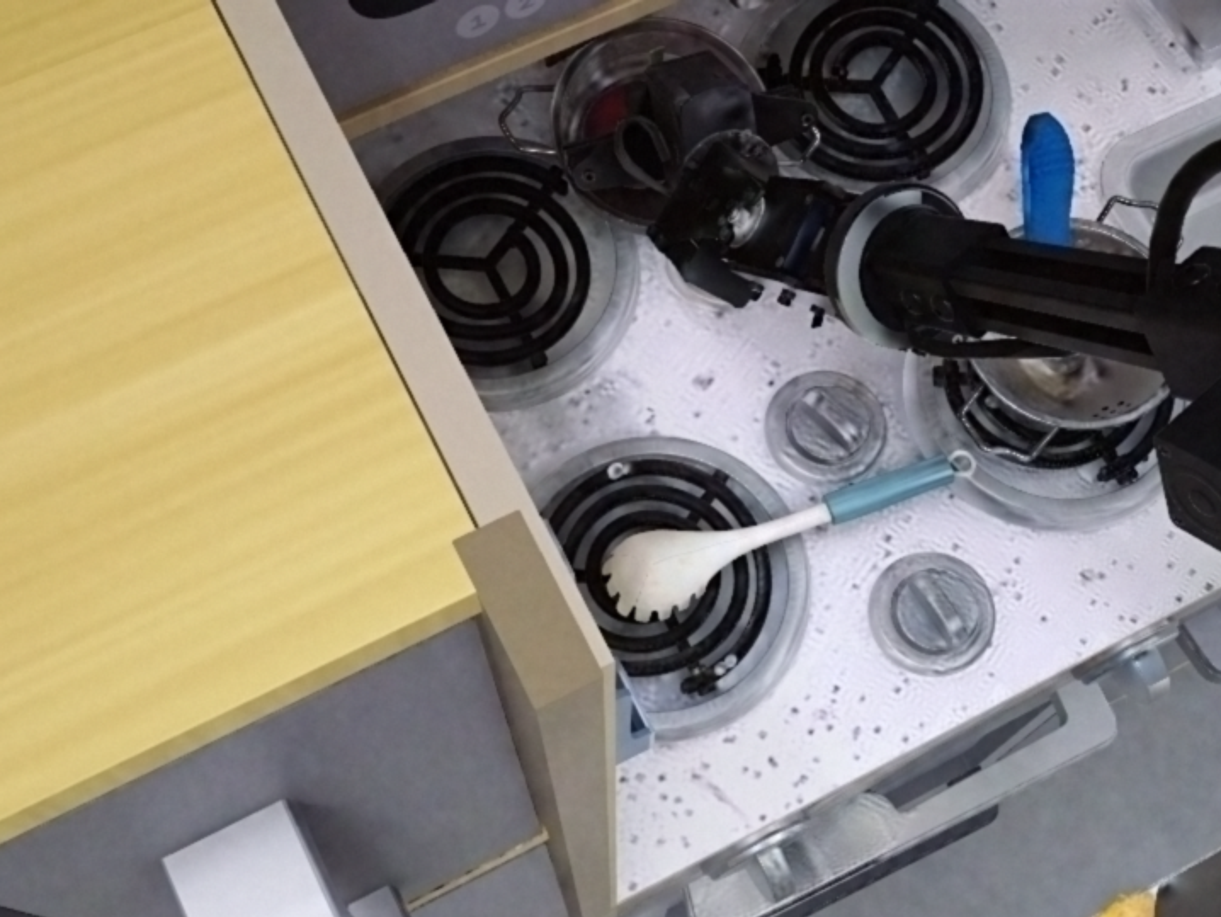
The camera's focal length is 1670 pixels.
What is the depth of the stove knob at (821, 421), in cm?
72.4
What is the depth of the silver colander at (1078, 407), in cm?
69.5
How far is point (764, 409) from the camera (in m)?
0.748
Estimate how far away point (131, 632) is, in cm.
24.8
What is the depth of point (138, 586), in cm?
25.0
